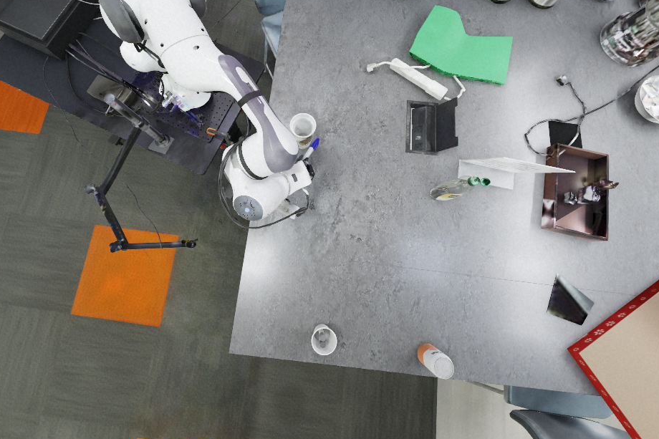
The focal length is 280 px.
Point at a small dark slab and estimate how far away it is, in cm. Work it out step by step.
Pixel: (574, 301)
Edges: (551, 293), (591, 307)
Apparent span = √((591 − 551)² + (307 − 293)²) = 42 px
Real span ≈ 14.2 cm
Depth = focal length × real span / apparent span = 280 × 14.2 / 42 = 94.7 cm
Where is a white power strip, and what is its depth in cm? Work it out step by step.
Pixel: (425, 81)
Edges: (401, 68), (443, 94)
Apparent span = √((443 − 401)² + (94 − 68)²) = 49 px
Real span ≈ 19.7 cm
Depth = focal length × real span / apparent span = 280 × 19.7 / 49 = 112.6 cm
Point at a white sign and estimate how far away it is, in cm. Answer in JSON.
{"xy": [504, 167], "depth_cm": 102.3}
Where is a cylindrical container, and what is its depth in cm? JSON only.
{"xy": [438, 367], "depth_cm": 84.5}
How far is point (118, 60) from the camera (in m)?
1.314
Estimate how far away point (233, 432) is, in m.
1.752
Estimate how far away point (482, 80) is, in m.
1.164
